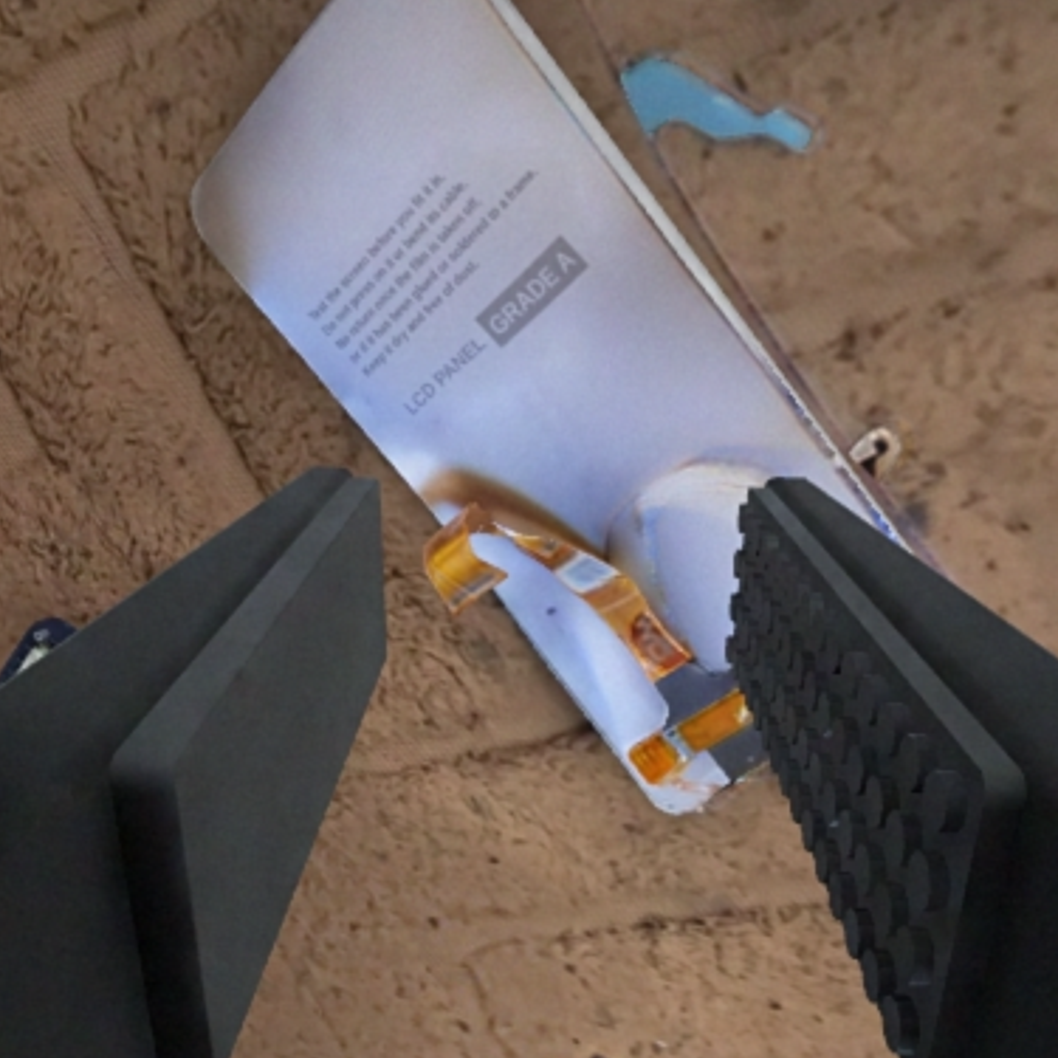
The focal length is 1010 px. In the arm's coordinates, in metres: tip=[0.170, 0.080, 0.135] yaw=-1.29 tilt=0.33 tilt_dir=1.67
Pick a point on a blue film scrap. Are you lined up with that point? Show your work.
Blue film scrap: pixel (670, 88)
Spot straight below the gripper: (715, 458)
Offset right in the image ≈ -0.014 m
Offset up in the image ≈ 0.066 m
Image right, in the arm's axes = (cos(yaw), sin(yaw)) = (cos(-1.29), sin(-1.29)) = (0.277, -0.961)
Image up, in the arm's axes = (-sin(yaw), cos(yaw)) = (0.961, 0.277)
Move = offset right × image right + offset up × image up = -0.014 × (0.277, -0.961) + 0.066 × (0.961, 0.277) = (0.060, 0.032) m
Goal = tip + move = (0.170, 0.080) + (0.060, 0.032) = (0.230, 0.112) m
Length of the move = √(0.060² + 0.032²) = 0.068 m
Lined up (within 0.02 m)? 0.068 ≥ 0.02, so no
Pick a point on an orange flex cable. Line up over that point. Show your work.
Orange flex cable: pixel (469, 579)
Spot straight below the gripper: (715, 458)
Offset right in the image ≈ -0.028 m
Offset up in the image ≈ -0.013 m
Image right, in the arm's axes = (cos(yaw), sin(yaw)) = (cos(-1.29), sin(-1.29)) = (0.277, -0.961)
Image up, in the arm's axes = (-sin(yaw), cos(yaw)) = (0.961, 0.277)
Move = offset right × image right + offset up × image up = -0.028 × (0.277, -0.961) + (-0.013) × (0.961, 0.277) = (-0.020, 0.023) m
Goal = tip + move = (0.170, 0.080) + (-0.020, 0.023) = (0.150, 0.103) m
Length of the move = √((-0.020)² + 0.023²) = 0.030 m
Lined up to begin with (within 0.02 m)? 0.030 ≥ 0.02, so no
